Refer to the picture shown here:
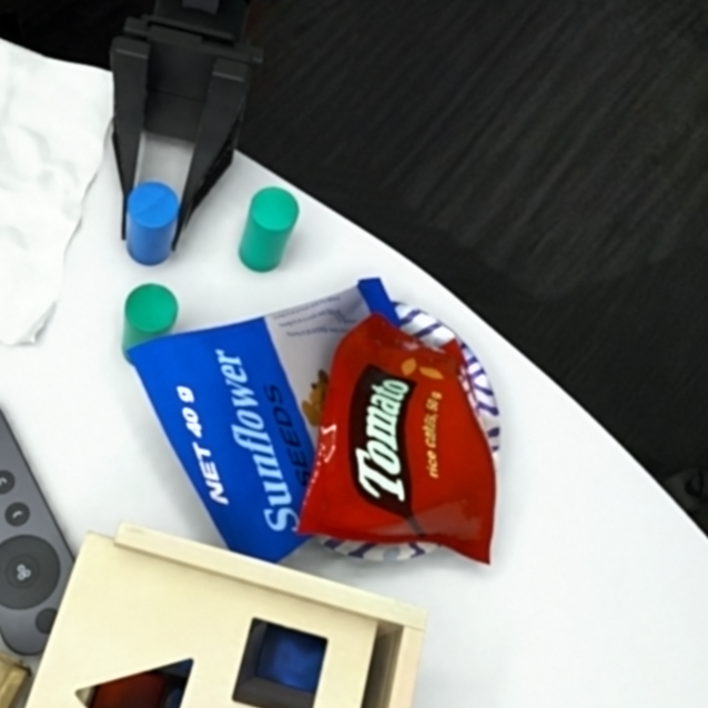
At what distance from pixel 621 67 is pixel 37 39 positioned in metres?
1.004

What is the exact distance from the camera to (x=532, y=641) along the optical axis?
2.023ft

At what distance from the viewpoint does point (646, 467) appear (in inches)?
61.18

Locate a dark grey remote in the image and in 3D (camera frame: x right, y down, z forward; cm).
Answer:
(11, 497), at (-18.7, 7.8, 57.0)

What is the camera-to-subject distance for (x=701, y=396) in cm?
162.0

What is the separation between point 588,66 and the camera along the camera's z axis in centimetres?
181.7

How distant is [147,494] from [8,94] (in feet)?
0.910

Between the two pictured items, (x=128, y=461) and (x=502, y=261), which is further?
(x=502, y=261)

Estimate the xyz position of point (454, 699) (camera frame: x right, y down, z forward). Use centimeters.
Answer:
(5.5, 19.0, 59.5)

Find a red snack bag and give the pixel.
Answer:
(405,436)

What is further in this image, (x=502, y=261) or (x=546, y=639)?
(x=502, y=261)

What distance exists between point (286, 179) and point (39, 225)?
97.9 centimetres

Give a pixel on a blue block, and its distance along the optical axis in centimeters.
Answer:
(149,199), 59.4 centimeters

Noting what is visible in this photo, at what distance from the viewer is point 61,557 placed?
1.853ft

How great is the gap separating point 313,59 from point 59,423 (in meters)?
1.215

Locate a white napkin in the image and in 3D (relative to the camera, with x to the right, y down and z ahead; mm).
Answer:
[16, 182], at (-212, -108, 642)

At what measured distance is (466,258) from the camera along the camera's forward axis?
1.615 m

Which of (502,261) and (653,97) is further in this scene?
(653,97)

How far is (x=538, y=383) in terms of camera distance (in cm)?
67.9

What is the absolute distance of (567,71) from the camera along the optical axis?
180.1 centimetres

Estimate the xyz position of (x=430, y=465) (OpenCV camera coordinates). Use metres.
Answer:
(0.039, 0.057, 0.548)
